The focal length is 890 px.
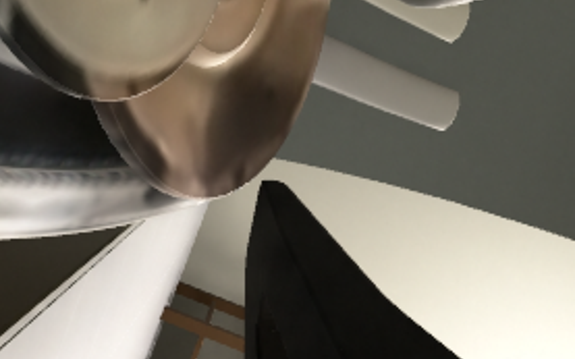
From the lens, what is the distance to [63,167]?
0.719 feet

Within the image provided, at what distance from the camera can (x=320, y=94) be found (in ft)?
1.068

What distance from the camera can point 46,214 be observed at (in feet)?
0.674

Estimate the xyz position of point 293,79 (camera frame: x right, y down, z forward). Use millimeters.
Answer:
(2, -29, 260)

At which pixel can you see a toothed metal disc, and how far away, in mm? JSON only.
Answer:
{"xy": [158, 19], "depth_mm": 184}

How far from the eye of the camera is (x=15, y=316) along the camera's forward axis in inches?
35.98

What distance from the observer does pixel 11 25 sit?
14.5 centimetres

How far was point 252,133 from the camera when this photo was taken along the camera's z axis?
24.2cm

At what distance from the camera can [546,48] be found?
1.332 feet

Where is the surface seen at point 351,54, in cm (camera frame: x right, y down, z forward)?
(2.3, -4.5, 32.6)

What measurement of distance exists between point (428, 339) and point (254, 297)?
0.037 meters

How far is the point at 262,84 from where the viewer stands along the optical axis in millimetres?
248
